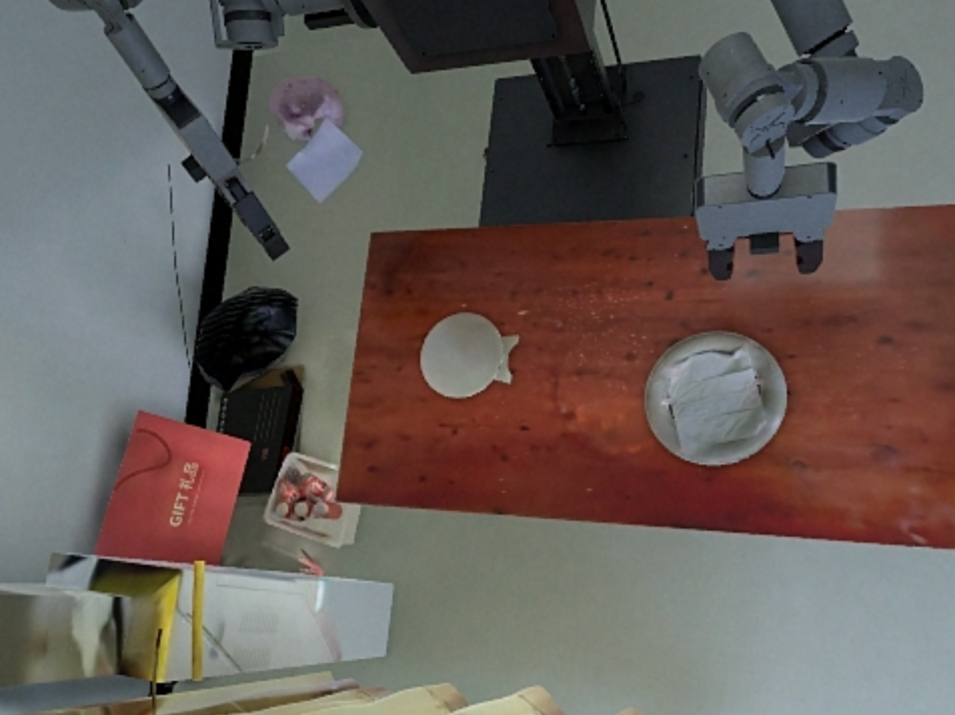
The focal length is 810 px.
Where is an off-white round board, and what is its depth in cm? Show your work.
Pixel: (449, 349)
Edge pixels: (422, 348), (508, 363)
Size in pixels = sqrt((508 - 422)^2 + (363 - 348)^2) = 87 px
Actual size: about 18.2 cm
Depth = focal length * actual size / size in pixels = 810 * 18.2 / 87 = 169.4 cm
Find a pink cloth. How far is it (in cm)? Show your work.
Pixel: (319, 95)
Edge pixels: (276, 120), (336, 92)
Size in pixels = sqrt((336 - 276)^2 + (120 - 92)^2) = 66 px
Actual size: about 23.3 cm
Depth = focal length * actual size / size in pixels = 810 * 23.3 / 66 = 286.0 cm
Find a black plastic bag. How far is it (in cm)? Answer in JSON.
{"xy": [237, 345], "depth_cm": 252.7}
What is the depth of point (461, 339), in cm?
161.8
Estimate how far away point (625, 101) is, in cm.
195.2
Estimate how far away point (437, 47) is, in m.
1.319
